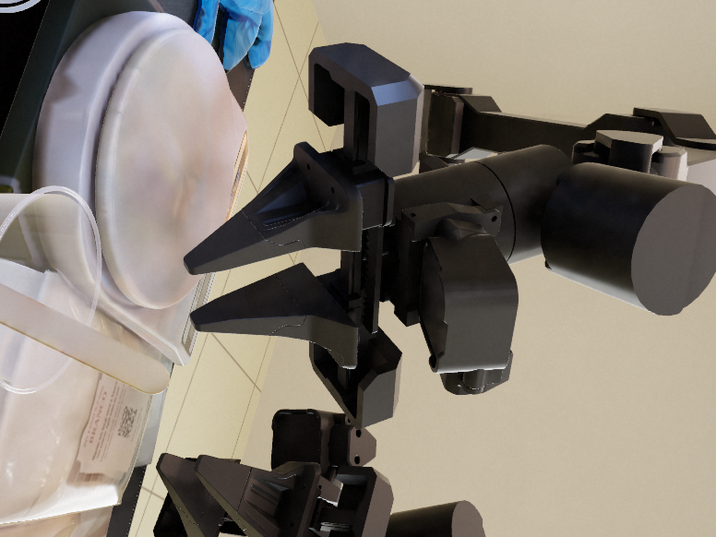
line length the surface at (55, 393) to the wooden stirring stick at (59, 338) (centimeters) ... 9.7
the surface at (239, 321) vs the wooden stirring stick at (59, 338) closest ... wooden stirring stick at (59, 338)
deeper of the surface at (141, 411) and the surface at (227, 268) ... surface at (141, 411)
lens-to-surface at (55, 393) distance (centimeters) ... 37.6
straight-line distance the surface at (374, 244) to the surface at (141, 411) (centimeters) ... 18.8
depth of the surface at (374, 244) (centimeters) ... 36.8
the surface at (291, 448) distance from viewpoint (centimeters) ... 57.2
